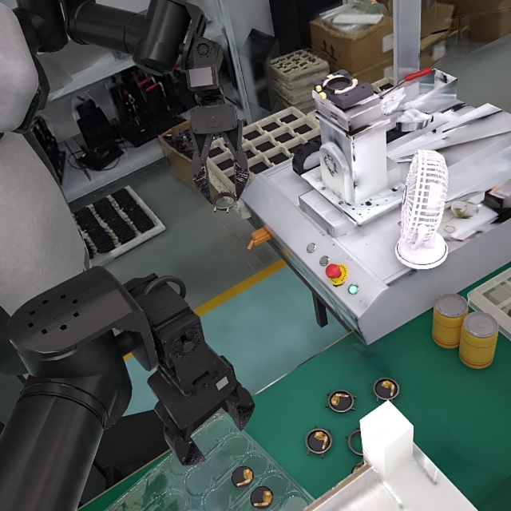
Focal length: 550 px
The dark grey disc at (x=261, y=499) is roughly 3.7 centimetres across.
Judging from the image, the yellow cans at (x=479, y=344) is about 10.2 centimetres long.
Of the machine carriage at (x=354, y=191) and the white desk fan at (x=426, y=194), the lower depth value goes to the white desk fan.
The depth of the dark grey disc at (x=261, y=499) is 85.5 centimetres.
